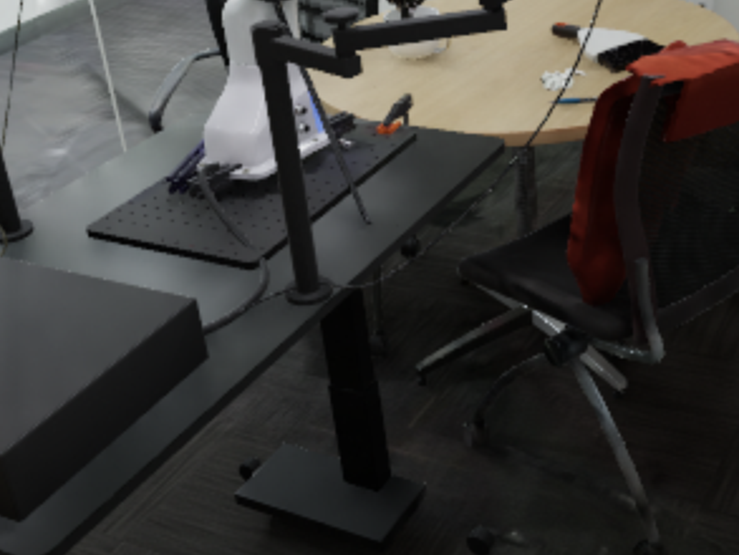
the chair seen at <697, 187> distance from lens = 6 ft
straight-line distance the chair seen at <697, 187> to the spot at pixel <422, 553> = 3 ft
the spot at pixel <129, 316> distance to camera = 4 ft
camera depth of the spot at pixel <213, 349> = 5 ft
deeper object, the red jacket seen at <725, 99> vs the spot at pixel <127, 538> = The spot at pixel <127, 538>
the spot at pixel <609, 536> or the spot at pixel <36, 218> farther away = The spot at pixel <609, 536>
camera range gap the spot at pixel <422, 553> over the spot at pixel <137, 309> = 3 ft
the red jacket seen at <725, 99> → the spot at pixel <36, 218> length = 3 ft
